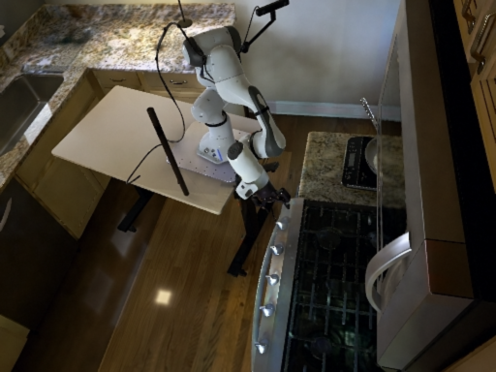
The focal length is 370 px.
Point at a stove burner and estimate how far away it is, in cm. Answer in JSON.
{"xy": [335, 239], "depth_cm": 152.6}
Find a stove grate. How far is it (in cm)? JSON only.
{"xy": [298, 259], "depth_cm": 146.2}
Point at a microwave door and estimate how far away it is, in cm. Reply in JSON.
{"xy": [403, 145], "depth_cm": 67.7}
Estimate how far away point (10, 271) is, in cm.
202.6
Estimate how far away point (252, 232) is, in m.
2.457
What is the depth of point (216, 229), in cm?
267.6
